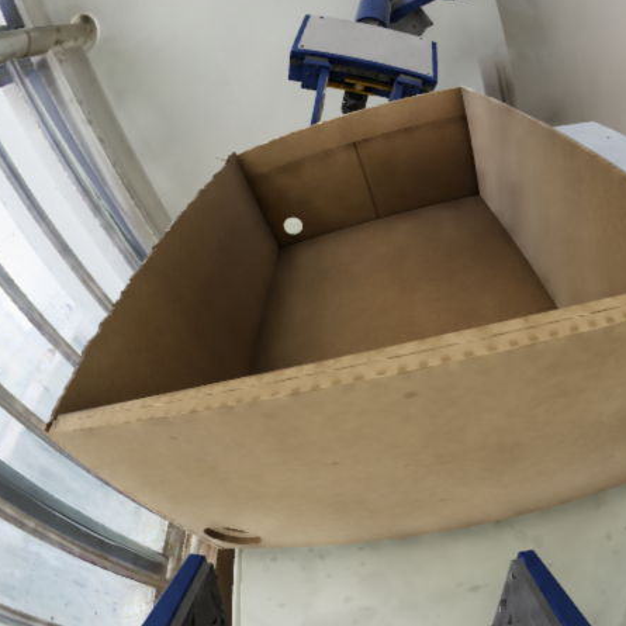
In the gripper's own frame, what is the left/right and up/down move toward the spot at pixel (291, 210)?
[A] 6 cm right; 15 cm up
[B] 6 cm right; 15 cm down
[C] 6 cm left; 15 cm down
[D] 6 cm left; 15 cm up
[D]
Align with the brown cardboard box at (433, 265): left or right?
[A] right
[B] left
[A]
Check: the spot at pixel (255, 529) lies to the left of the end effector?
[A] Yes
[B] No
[A]
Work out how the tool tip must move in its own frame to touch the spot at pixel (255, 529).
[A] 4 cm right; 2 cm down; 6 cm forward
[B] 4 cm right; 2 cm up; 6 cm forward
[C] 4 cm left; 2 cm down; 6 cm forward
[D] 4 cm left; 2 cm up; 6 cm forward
[C]
